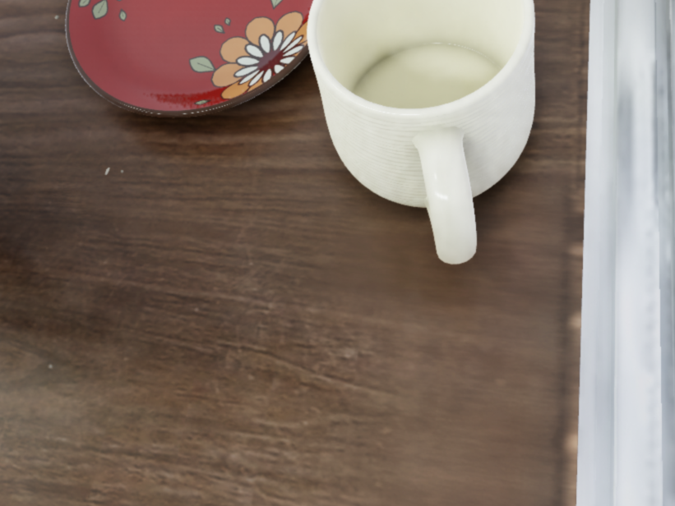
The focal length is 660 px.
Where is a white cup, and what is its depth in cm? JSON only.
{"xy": [423, 124], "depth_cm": 24.8}
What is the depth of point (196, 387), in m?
0.310
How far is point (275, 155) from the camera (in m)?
0.347
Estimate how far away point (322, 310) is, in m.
0.314
